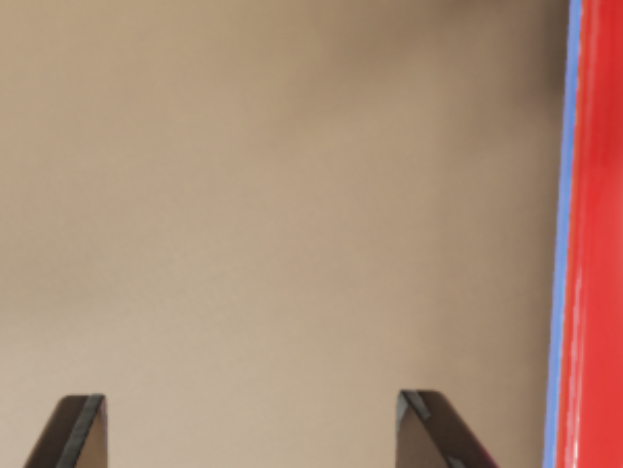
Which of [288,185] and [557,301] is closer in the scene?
[557,301]

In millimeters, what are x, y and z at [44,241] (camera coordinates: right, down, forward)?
(-70, 2, 217)

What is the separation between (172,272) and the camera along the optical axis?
0.22 metres

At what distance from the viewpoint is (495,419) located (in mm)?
227

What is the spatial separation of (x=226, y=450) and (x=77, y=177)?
0.08 meters

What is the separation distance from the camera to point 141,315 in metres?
0.22

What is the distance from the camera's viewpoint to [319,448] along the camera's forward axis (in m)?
0.23

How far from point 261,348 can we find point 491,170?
0.07 meters

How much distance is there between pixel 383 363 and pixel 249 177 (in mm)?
60

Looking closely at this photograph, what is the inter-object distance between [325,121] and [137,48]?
0.05m

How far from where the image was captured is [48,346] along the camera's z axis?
22.2 centimetres

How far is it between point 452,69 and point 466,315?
63mm

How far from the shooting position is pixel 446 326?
0.22 meters

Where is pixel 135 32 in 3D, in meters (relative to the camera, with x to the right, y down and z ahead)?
(-0.045, -0.051, 0.208)

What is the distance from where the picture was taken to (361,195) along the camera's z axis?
216mm

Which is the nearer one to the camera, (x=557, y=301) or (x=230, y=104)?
(x=557, y=301)

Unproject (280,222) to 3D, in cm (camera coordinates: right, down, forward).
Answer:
(-0.8, -0.3, 21.7)

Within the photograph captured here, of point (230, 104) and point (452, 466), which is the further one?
point (230, 104)

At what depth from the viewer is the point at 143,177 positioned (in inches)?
8.44

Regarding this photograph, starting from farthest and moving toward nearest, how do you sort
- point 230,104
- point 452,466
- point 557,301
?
point 230,104 → point 557,301 → point 452,466

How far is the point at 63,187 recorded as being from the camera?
21.5 centimetres

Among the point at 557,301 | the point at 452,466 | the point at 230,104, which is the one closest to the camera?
the point at 452,466
